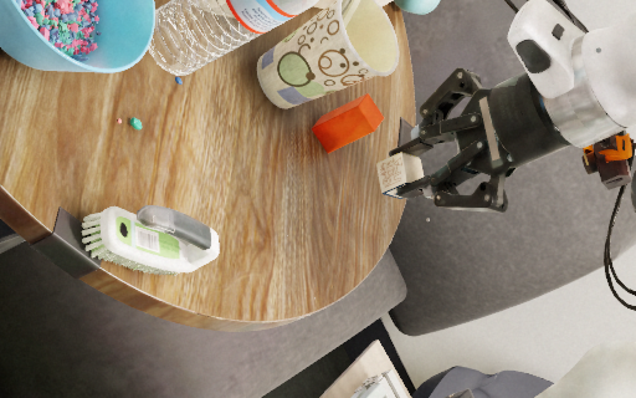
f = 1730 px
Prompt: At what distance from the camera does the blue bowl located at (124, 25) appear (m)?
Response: about 1.41 metres

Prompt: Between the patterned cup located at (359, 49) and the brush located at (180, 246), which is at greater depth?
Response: the patterned cup

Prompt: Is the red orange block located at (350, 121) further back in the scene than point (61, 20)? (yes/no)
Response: yes

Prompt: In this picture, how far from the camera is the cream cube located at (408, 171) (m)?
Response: about 1.57 metres

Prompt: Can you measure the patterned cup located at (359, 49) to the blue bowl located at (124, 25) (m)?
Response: about 0.29 metres

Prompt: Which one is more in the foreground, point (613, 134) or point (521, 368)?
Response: point (613, 134)

